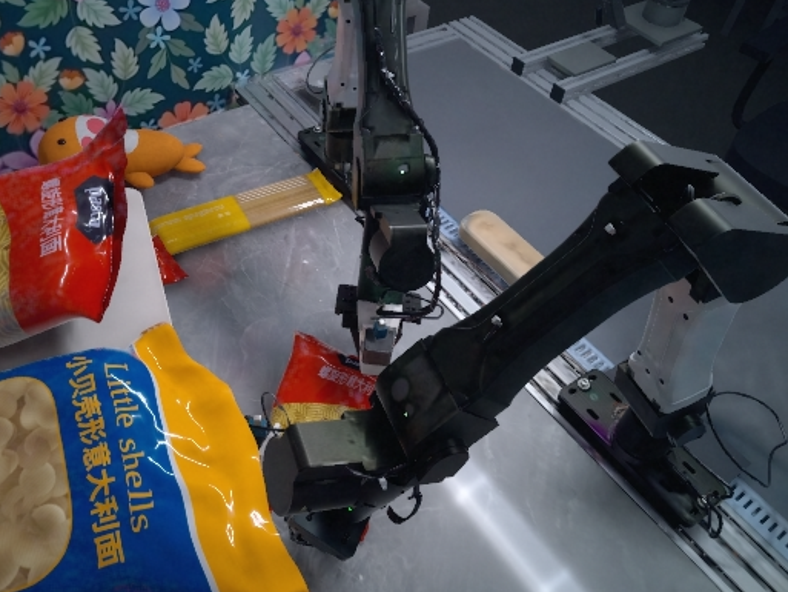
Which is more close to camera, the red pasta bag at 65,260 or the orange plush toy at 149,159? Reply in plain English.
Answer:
When the red pasta bag at 65,260 and the orange plush toy at 149,159 are compared by distance to the camera, the closer is the red pasta bag.
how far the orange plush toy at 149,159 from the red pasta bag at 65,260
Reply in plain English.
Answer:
In the real scene, the orange plush toy at 149,159 and the red pasta bag at 65,260 are separated by 67.3 cm, point to point.
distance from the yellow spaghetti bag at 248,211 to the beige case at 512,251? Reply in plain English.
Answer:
The beige case at 512,251 lies at a distance from the yellow spaghetti bag at 248,211 of about 39.3 cm.
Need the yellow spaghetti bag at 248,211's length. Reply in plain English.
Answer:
The longest side of the yellow spaghetti bag at 248,211 is approximately 27.8 cm.
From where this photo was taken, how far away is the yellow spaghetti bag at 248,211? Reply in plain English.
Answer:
The camera is separated from the yellow spaghetti bag at 248,211 by 100.5 cm.
